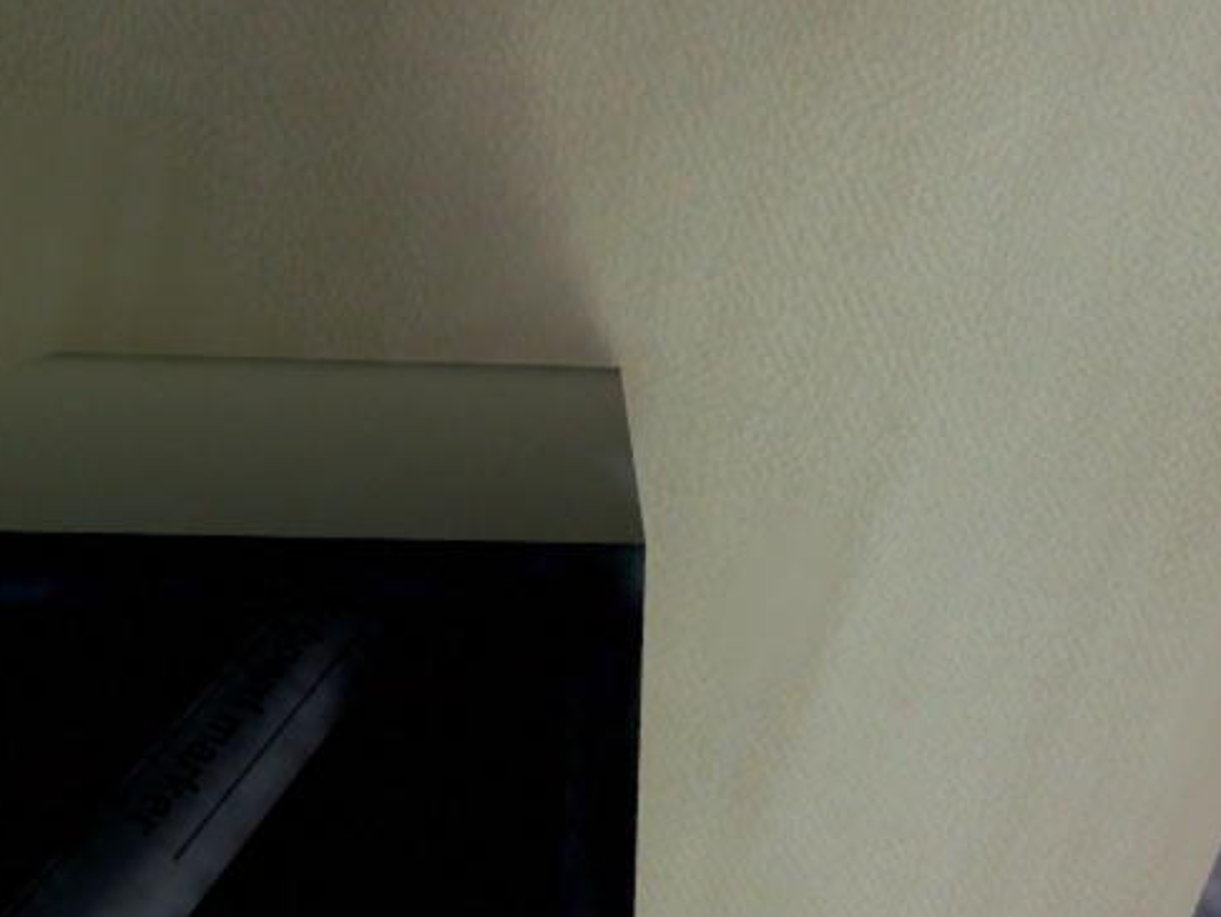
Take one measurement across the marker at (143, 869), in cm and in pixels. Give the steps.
Physical size ≈ 1.6 cm
Edge pixels: (87, 817), (190, 913)
Size in the image = sqrt((190 - 87)^2 + (913 - 817)^2) = 141 px
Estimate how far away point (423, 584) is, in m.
0.104
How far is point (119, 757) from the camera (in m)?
0.229
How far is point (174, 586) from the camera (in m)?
0.103
